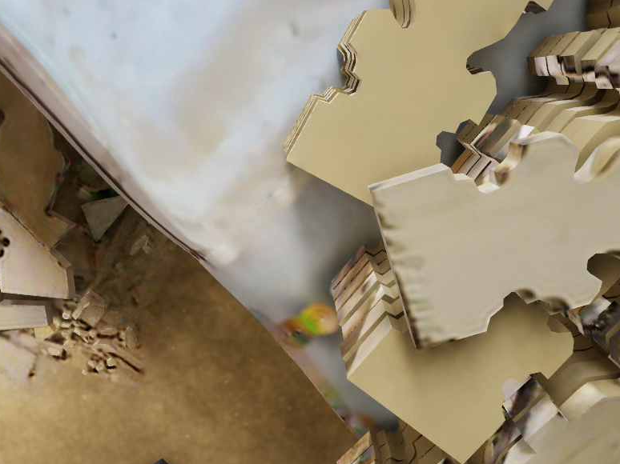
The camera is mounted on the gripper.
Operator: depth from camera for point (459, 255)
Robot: 21.5 cm
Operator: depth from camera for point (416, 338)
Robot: 22.3 cm
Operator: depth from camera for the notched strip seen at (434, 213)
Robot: 21.1 cm
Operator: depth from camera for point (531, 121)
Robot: 26.9 cm
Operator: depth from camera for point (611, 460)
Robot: 25.5 cm
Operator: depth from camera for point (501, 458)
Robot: 26.9 cm
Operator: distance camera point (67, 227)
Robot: 50.2 cm
